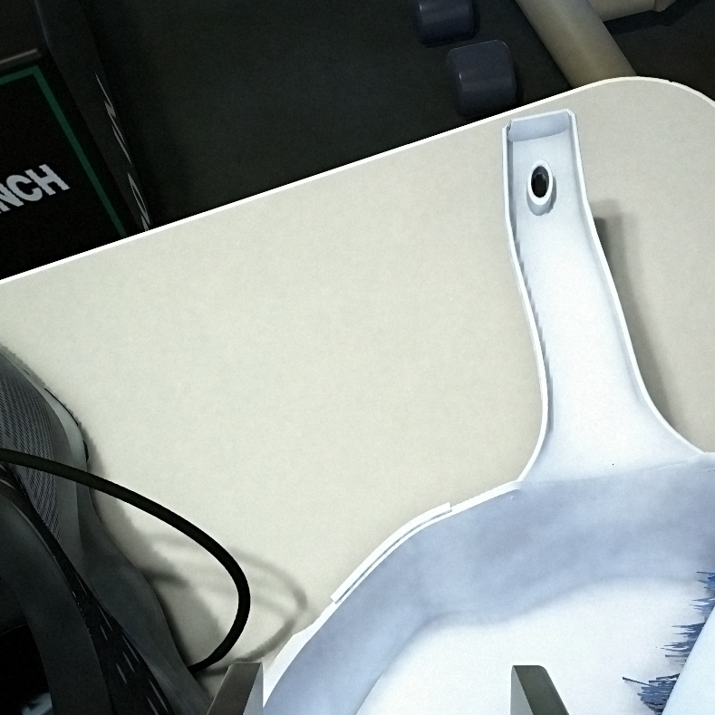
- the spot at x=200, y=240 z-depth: 0.450 metres
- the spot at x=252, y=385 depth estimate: 0.410 metres
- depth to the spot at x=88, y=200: 1.229 metres
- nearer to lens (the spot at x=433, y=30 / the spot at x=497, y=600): the spot at x=497, y=600
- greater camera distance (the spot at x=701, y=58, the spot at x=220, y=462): the spot at x=701, y=58
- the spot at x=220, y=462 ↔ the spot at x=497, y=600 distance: 0.118 metres
